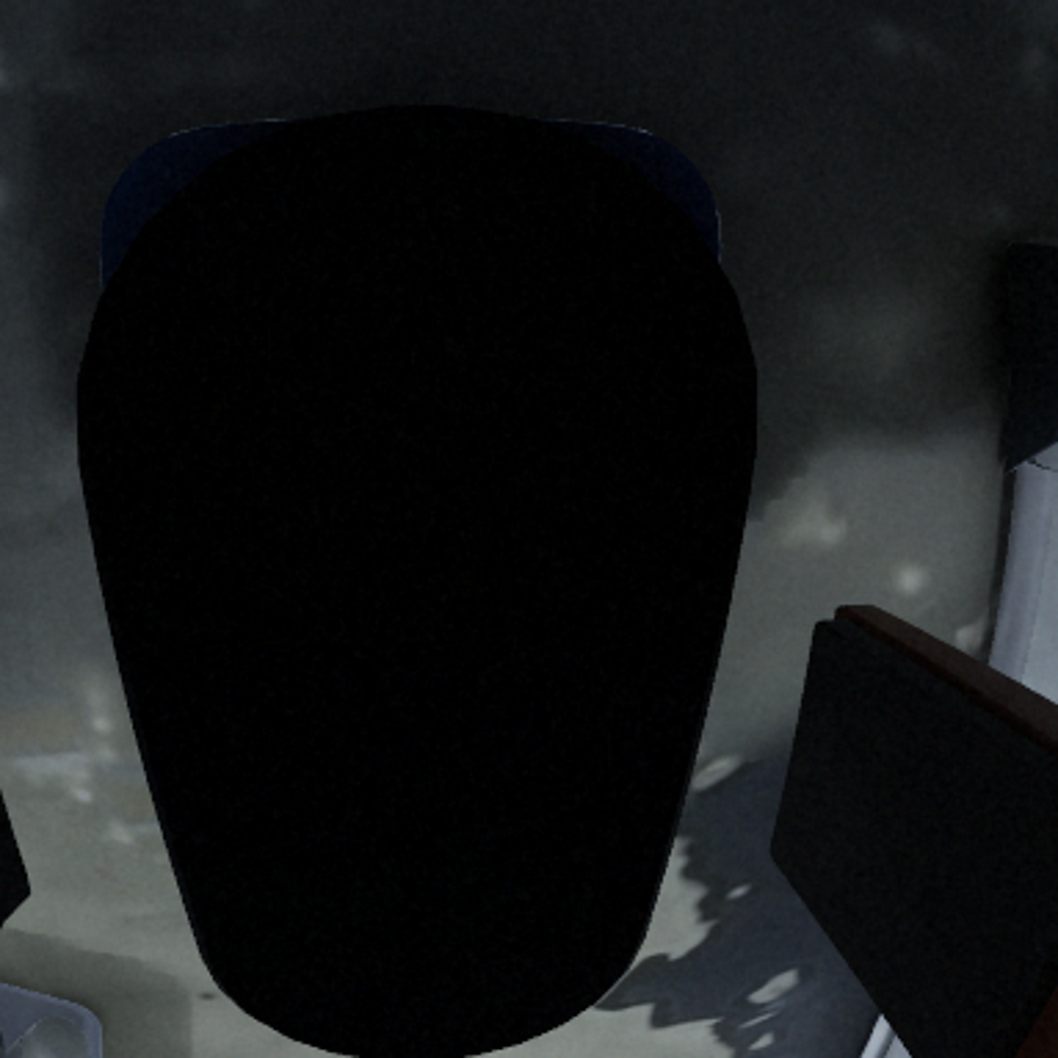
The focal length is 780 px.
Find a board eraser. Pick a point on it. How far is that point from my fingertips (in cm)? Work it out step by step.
Where the fingertips would meet: pixel (404, 770), depth ≈ 6.5 cm
Board eraser: pixel (451, 620), depth ≈ 6.7 cm
Forward = object depth - fingertip depth = 6.7 - 6.5 = 0.2 cm
Right of the fingertips ≈ 0.4 cm
Down from the fingertips ≈ -1.3 cm
Distance = √(forward² + right² + down²) = √(0.2² + 0.4² + (-1.3)²) = 1.4 cm
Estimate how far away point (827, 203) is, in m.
0.095
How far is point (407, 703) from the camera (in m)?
0.071
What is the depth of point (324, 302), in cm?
5.4
